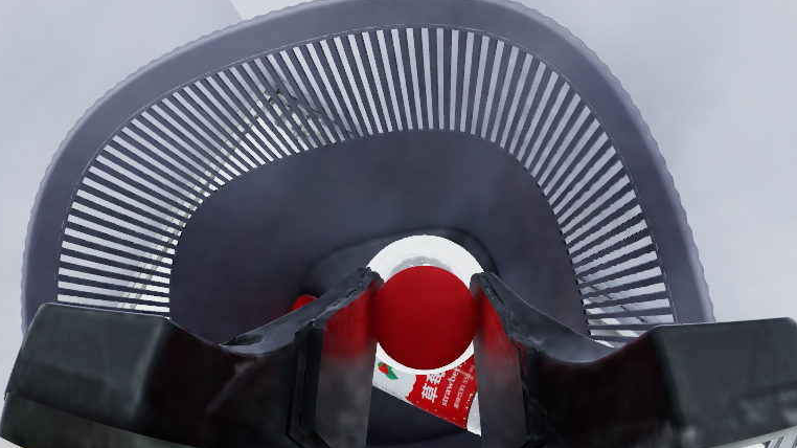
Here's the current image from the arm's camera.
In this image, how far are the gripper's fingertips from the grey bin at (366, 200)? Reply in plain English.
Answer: From the fingertips, the distance to the grey bin at (366, 200) comes to 19.2 cm.
